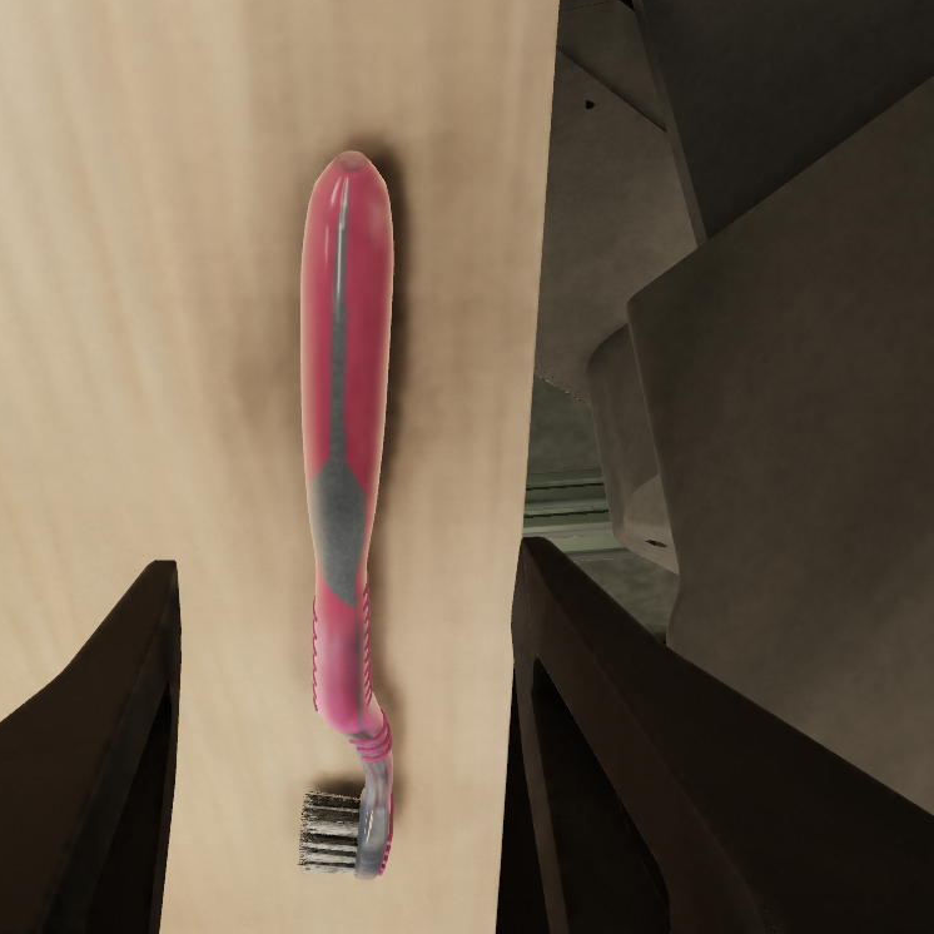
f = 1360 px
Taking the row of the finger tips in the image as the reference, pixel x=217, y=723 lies below it.
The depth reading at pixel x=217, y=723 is 24cm.
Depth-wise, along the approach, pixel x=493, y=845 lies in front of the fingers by 6cm.
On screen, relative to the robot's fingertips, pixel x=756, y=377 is higher.
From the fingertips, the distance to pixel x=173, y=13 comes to 7cm.
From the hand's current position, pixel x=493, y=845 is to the right.
